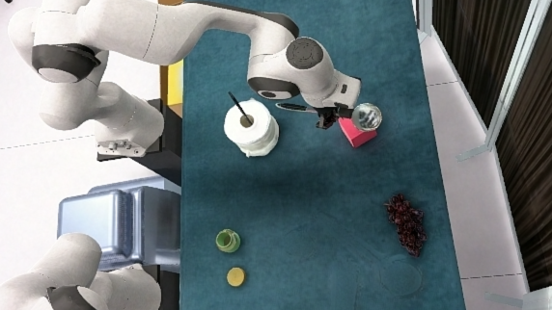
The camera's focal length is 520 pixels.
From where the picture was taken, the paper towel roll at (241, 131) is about 1.42 m away.
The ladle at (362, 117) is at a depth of 1.29 m.
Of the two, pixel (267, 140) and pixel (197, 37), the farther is pixel (267, 140).
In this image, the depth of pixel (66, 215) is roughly 1.56 m.
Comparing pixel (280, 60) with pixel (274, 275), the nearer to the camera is pixel (280, 60).
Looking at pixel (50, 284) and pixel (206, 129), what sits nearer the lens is pixel (50, 284).
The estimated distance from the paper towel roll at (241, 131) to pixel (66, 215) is 0.59 m.
